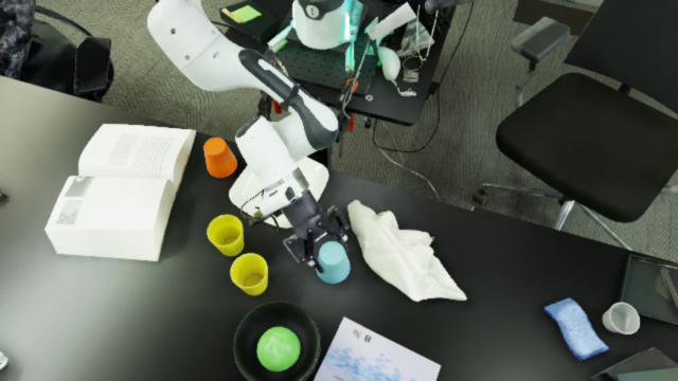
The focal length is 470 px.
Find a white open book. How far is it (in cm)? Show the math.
Position in the image: (132, 185)
Edge pixels: (72, 175), (172, 205)
Span in the image = √((172 − 72)² + (205 − 175)²) = 104 px
Actual span ≈ 24.7 cm
Depth = focal length × actual span ÷ span in the image = 470 × 24.7 ÷ 104 = 111.6 cm
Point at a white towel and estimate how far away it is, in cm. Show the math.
Position in the image: (414, 256)
Edge pixels: (349, 216), (466, 299)
Span in the image = √((466 − 349)² + (299 − 216)²) = 143 px
Actual span ≈ 31.4 cm
Depth = focal length × actual span ÷ span in the image = 470 × 31.4 ÷ 143 = 103.2 cm
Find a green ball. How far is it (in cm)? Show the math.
Position in the image: (273, 349)
Edge pixels: (278, 327), (278, 371)
Span in the image = 371 − 327 = 44 px
Actual span ≈ 7.9 cm
Depth = focal length × actual span ÷ span in the image = 470 × 7.9 ÷ 44 = 84.4 cm
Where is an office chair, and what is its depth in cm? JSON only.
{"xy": [608, 166], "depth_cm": 148.8}
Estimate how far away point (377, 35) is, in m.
1.144
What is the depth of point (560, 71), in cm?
239.8
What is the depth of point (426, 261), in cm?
102.9
